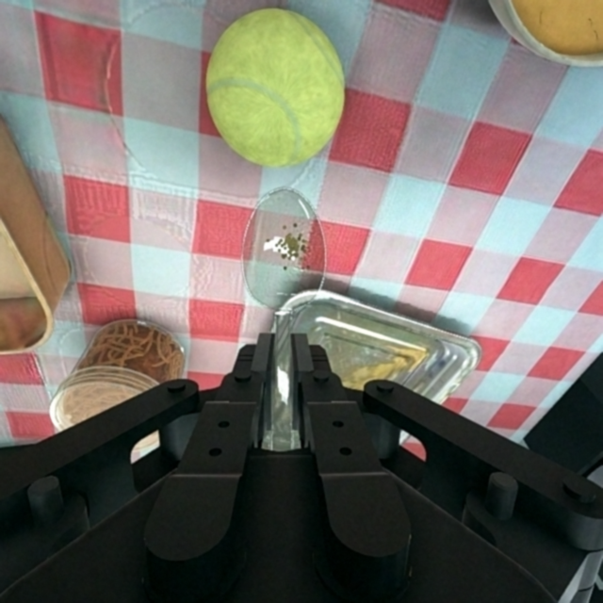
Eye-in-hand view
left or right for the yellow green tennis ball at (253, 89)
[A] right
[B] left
B
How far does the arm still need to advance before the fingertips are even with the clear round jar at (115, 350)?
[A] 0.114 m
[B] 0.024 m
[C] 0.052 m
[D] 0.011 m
A
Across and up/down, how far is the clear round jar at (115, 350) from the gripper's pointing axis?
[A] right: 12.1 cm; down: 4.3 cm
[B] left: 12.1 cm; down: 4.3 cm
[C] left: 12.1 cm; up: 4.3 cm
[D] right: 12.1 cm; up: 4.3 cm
B
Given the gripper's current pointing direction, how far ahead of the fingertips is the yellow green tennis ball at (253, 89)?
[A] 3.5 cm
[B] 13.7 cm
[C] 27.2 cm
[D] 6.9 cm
A
